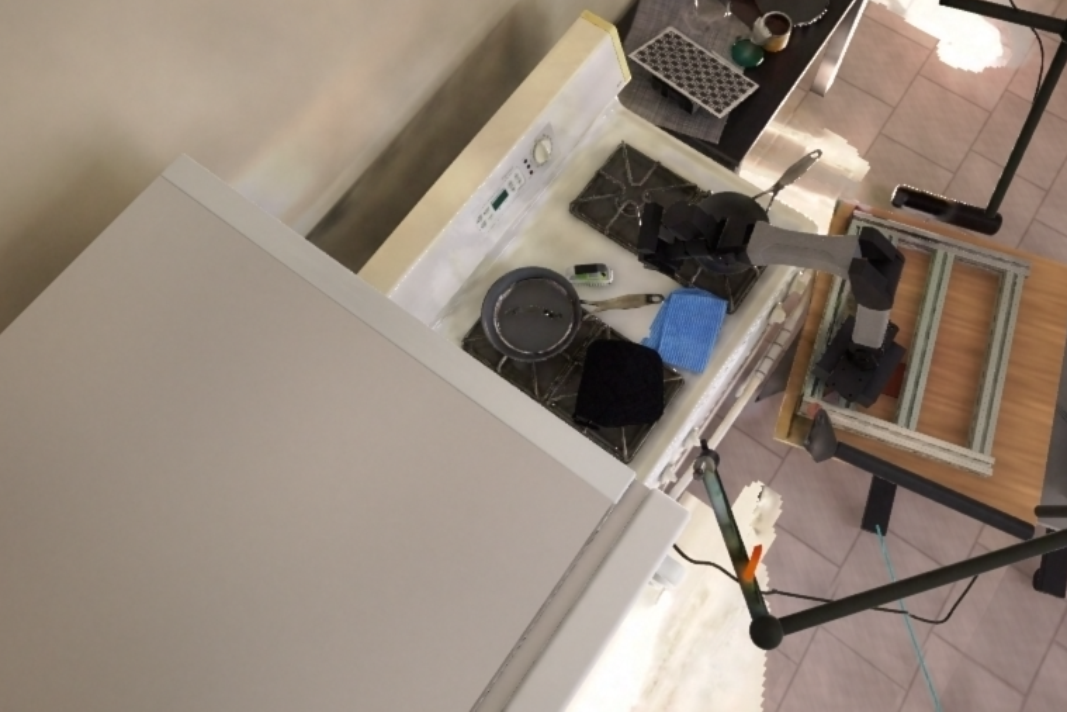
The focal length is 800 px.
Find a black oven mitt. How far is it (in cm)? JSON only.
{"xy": [629, 369], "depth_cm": 160.5}
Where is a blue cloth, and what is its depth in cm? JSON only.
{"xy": [683, 317], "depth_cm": 171.7}
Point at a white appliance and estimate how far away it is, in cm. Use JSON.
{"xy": [615, 588], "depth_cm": 79.3}
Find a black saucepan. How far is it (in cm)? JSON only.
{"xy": [737, 203], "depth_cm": 171.9}
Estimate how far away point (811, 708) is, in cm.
227.4
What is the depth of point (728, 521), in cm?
124.1
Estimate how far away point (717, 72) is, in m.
2.096
